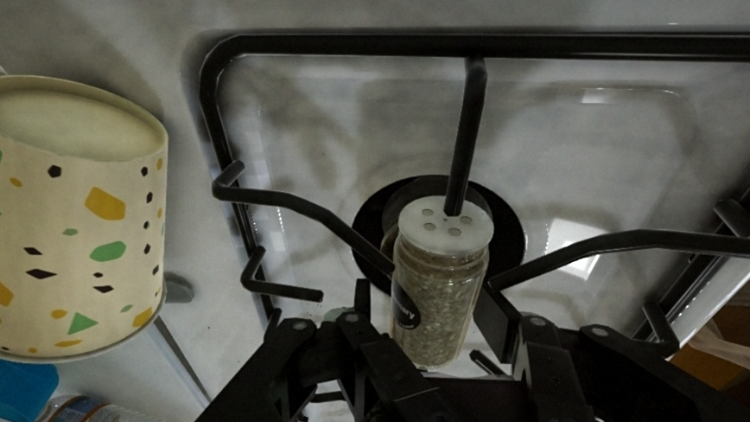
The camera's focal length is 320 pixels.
how much to nudge the hand left or right for the point at (x=397, y=175) Answer: left by 1.2 cm
How far across, left or right, is the point at (x=257, y=315) from the jaws? Answer: left by 10.8 cm
Along the line the hand is pointing, how far ahead of the fingertips does the point at (x=257, y=315) lie? Answer: 5.9 cm
gripper pushed 3.7 cm where it points... still short of the point at (x=397, y=175)? Answer: no
